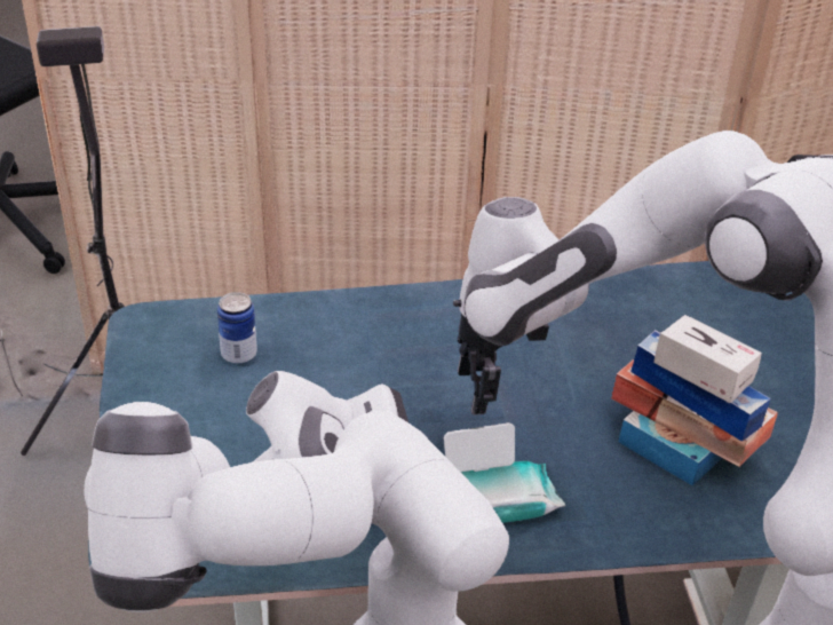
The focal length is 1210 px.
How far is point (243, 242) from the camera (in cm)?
287.0
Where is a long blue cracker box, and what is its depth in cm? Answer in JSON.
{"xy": [735, 421], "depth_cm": 175.3}
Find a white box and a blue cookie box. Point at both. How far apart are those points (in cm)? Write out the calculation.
White box: pixel (734, 364), depth: about 171.8 cm
Blue cookie box: pixel (666, 443), depth: about 183.7 cm
Gap across the image: about 12.6 cm
Depth gap = 183.7 - 171.8 = 11.9 cm
Distance = sqrt(gap across the image^2 + depth gap^2) = sqrt(12.6^2 + 11.9^2) = 17.3 cm
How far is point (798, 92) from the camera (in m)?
2.389
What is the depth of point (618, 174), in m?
2.546
